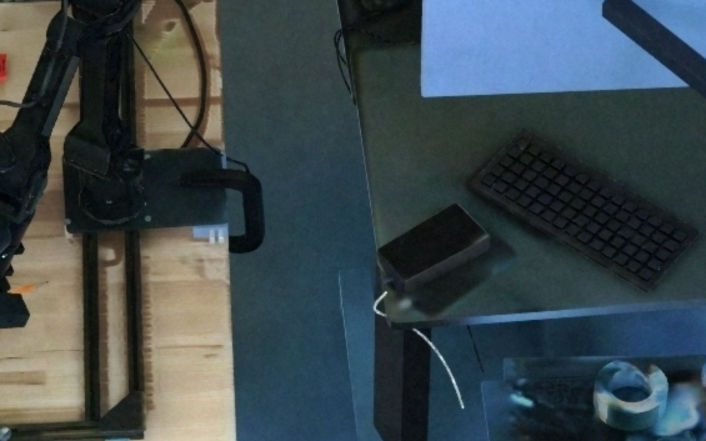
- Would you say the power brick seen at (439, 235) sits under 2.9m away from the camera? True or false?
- false
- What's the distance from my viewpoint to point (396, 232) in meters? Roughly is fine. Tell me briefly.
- It's about 4.5m away.
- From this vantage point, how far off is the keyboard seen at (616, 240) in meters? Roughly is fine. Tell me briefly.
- Depth: 4.5m.
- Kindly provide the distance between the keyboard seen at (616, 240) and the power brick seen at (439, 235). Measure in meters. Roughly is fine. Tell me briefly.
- 0.2m or so.
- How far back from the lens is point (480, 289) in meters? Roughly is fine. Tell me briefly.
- Approximately 4.5m.
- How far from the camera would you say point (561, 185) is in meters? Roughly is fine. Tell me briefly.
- About 4.6m.
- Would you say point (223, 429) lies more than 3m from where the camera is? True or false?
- true
